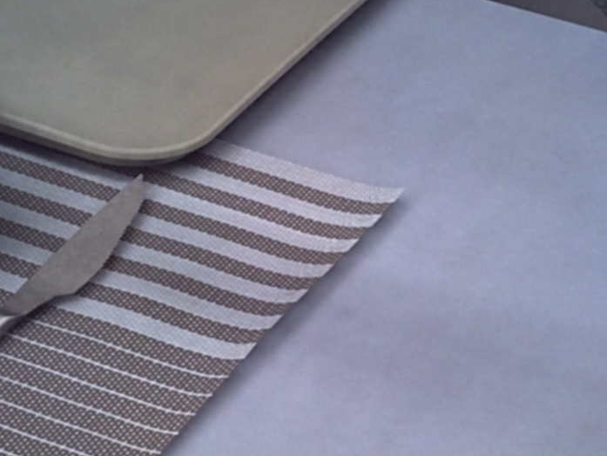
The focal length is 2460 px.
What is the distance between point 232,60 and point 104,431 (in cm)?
28.8

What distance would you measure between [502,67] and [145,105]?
0.576ft

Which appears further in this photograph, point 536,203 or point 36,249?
point 536,203

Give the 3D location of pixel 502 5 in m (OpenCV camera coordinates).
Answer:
(0.097, -0.108, 1.196)

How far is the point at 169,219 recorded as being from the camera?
1.000 metres

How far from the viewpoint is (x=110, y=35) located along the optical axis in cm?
113.0

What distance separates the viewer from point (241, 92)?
1.089 metres

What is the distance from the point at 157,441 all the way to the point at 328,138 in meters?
0.241

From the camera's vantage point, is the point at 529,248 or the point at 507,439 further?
the point at 529,248

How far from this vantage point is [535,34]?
1172 millimetres

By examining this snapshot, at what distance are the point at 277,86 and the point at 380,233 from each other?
0.420 feet

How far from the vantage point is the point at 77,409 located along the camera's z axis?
0.884 m

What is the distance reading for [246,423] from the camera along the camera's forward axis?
88.9 centimetres

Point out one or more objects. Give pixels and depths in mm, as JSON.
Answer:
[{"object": "silver table knife", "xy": [80, 263], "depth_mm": 958}]

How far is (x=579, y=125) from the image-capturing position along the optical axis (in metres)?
1.098

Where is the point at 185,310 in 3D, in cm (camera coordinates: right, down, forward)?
(-4.5, 3.2, 94.3)

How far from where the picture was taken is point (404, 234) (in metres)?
1.007

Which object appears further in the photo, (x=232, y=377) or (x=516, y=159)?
(x=516, y=159)
